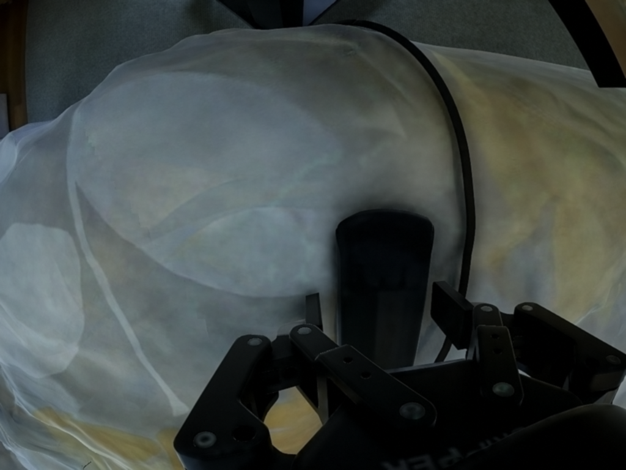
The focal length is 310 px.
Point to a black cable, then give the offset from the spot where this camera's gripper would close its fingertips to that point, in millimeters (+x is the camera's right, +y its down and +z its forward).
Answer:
(448, 101), offset (36, -105, -24)

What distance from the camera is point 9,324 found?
0.434 ft

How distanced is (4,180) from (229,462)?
0.200 m

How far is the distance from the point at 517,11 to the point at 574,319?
999 millimetres

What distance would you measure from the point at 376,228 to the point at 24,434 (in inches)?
16.92

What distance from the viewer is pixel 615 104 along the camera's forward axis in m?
0.150

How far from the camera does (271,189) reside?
0.430 feet

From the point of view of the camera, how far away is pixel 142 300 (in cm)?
13.4

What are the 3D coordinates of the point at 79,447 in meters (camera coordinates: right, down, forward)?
(-0.271, 0.246, 0.230)

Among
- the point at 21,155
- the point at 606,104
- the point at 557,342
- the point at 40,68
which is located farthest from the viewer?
the point at 40,68

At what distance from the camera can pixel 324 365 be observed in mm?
87

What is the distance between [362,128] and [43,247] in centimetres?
17.4

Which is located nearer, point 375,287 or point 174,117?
point 174,117

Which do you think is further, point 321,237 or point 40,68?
point 40,68

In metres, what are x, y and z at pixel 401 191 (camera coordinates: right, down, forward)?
(0.046, -0.022, 0.156)

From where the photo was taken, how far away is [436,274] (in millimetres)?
175

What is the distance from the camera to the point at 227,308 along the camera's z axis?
14.1 cm

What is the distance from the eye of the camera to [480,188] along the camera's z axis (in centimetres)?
15.9
